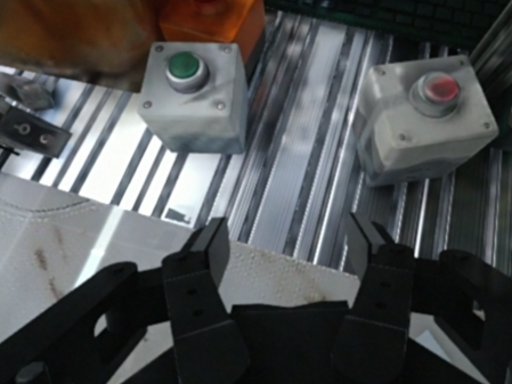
Q1. What translation of the gripper, in its own frame, lands the fingertips on the light grey button box located at x=417, y=133? Report lengths in centimeters. Roughly is fine.
A1. Head 9 cm to the right, 4 cm up and 7 cm forward.

Q2. How much should the claw move across and up or down to aim at the spot at x=159, y=260? Report lengths in centimeters. Roughly is fine.
A2. Roughly 11 cm to the left and 7 cm down.

Q3. if the hand moves 20 cm straight ahead, does it still fall short of the spot at x=159, y=260
(Y/N)
A3. N

